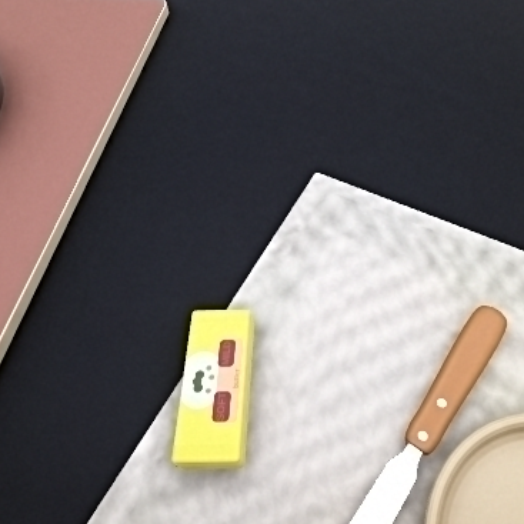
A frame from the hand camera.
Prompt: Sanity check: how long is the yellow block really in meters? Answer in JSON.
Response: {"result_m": 0.081}

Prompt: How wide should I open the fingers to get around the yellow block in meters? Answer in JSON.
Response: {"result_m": 0.035}

